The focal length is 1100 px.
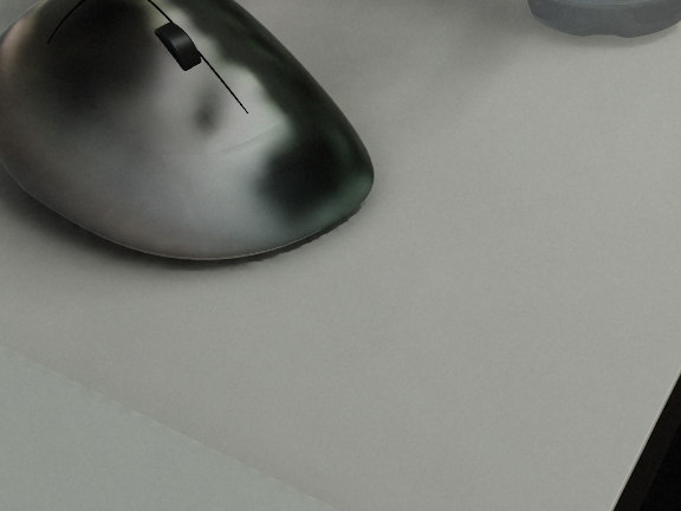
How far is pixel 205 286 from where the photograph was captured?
1.034 feet

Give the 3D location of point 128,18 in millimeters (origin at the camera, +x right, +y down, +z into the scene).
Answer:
(-60, -67, 309)

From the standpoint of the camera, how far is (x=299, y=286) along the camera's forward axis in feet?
1.021

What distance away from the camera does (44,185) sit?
1.074 feet

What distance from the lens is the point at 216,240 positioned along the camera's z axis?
313 mm

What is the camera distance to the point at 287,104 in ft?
1.054

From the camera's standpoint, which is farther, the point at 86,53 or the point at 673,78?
the point at 673,78

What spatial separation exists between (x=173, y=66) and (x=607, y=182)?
0.439 ft

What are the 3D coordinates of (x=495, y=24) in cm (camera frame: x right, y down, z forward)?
(5.8, -8.7, 41.3)

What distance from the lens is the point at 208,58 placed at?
12.32 inches

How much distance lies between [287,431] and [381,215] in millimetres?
86

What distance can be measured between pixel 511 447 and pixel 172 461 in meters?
0.096

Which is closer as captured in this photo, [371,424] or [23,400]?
[23,400]

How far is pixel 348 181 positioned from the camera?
0.328 metres

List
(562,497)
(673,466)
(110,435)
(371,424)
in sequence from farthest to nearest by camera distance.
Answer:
(673,466)
(371,424)
(562,497)
(110,435)

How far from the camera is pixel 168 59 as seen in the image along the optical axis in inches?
12.11

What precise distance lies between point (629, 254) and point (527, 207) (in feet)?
0.115
